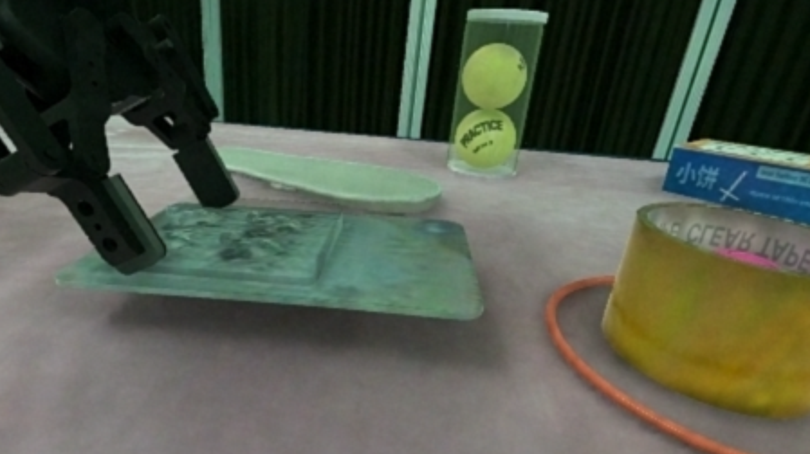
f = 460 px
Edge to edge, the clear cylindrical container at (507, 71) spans 2.9 inches.
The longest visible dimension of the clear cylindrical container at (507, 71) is 6.0 inches.
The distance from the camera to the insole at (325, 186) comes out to 15.5 inches.
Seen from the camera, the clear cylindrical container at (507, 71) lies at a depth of 17.7 inches.
